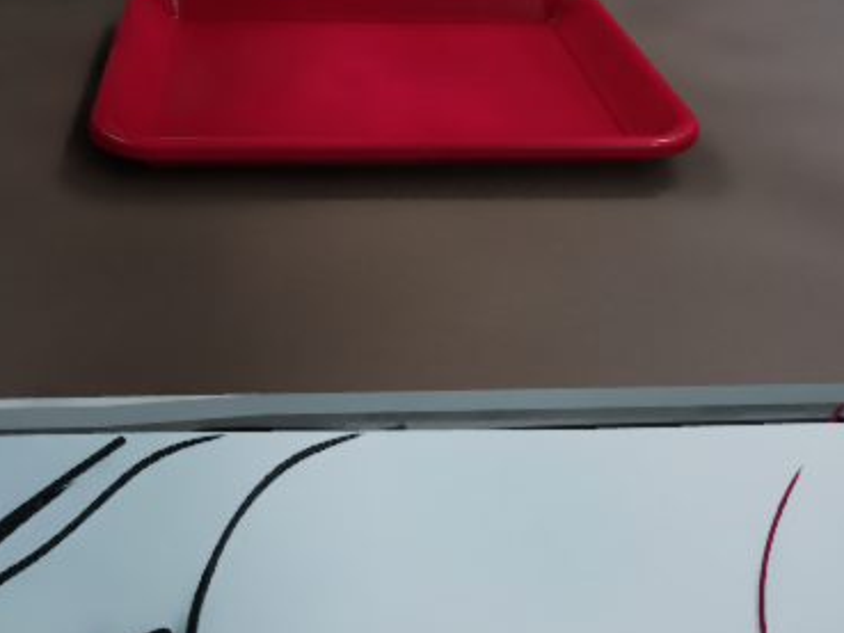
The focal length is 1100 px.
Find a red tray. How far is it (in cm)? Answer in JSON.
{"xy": [522, 101], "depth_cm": 68.6}
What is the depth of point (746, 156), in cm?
64.2
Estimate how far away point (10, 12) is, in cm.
79.1
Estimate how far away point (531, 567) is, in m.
0.370
